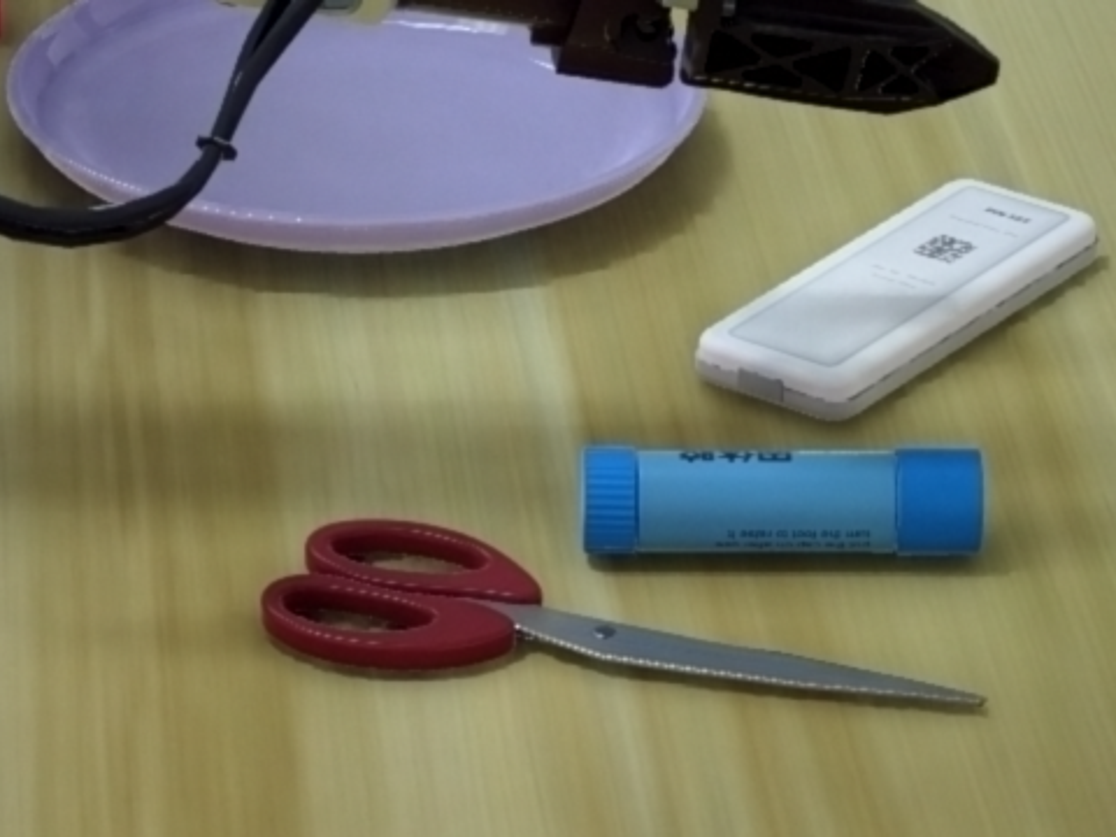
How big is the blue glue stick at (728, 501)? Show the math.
Actual size ≈ 9.8 cm
Edge pixels: (581, 501), (983, 501)
Apparent size = 983 - 581 = 402 px
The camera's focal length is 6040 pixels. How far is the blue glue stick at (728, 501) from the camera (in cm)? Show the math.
Distance from the camera = focal length · actual size / apparent size = 6040 · 9.8 / 402 = 147.2 cm
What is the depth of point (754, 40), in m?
1.442
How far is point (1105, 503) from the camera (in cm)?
151.5
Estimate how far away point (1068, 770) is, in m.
1.394
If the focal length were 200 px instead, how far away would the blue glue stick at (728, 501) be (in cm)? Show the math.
Distance from the camera = focal length · actual size / apparent size = 200 · 9.8 / 402 = 4.9 cm
